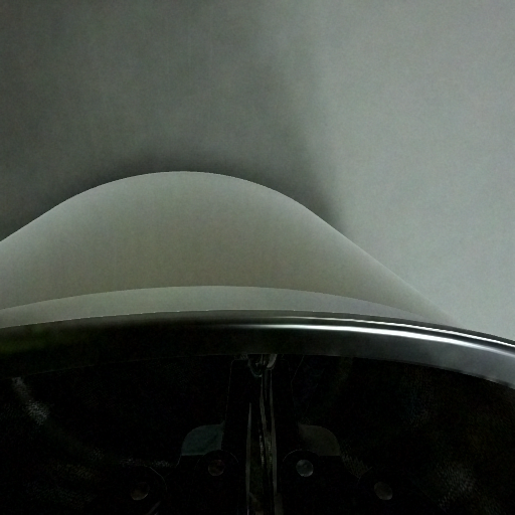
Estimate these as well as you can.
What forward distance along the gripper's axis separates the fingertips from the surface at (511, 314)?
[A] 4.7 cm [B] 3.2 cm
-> A
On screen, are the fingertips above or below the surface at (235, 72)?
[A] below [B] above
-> A
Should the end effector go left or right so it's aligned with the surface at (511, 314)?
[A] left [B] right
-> B
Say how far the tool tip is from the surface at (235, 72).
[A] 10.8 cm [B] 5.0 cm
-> A
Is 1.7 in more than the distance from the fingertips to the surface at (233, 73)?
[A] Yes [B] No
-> B
